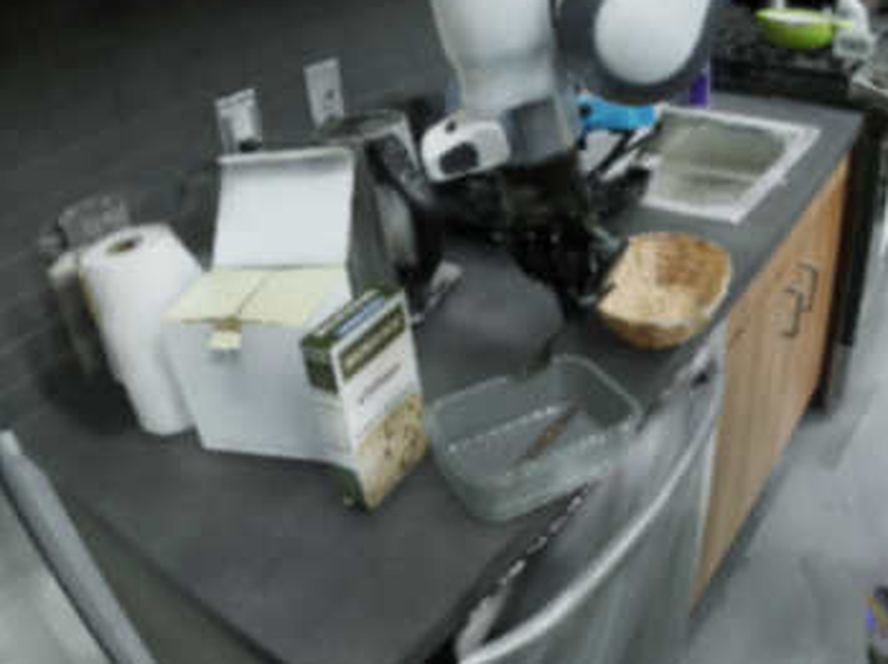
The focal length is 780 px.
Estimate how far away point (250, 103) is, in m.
1.017
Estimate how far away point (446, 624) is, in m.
0.586
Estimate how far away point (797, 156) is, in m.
1.324
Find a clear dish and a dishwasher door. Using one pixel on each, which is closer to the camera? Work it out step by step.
Clear dish: at (471, 461), depth ≈ 70.8 cm
Dishwasher door: at (611, 591), depth ≈ 86.9 cm
Depths: 70.8 < 86.9
Answer: clear dish
